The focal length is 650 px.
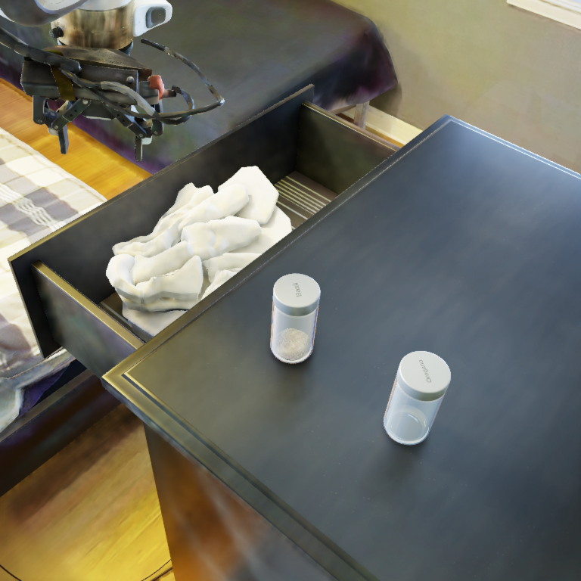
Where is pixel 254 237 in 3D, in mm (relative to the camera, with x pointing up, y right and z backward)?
(77, -52, -939)

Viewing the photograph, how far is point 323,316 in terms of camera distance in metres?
0.712

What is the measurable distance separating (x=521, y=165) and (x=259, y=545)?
24.58 inches

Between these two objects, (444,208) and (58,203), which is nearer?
(444,208)

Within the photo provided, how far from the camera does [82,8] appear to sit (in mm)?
642

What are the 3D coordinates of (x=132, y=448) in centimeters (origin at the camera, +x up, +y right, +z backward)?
(-46.0, -46.0, -189.6)

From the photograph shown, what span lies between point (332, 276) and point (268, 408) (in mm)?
195

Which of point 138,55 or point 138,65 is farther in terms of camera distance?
point 138,55

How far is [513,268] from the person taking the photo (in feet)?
2.566

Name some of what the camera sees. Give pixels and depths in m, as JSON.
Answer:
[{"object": "clear jar", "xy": [406, 414], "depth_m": 0.571}]

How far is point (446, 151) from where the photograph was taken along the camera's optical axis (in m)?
0.941

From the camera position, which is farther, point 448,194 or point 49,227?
point 49,227

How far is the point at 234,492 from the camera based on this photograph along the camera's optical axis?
57.5 centimetres

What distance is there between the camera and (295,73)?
241.6 cm

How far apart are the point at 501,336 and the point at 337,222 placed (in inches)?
9.63

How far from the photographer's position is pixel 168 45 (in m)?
2.506

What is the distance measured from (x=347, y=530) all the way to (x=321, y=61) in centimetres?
223.0

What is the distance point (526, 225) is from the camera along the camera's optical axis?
0.838 meters
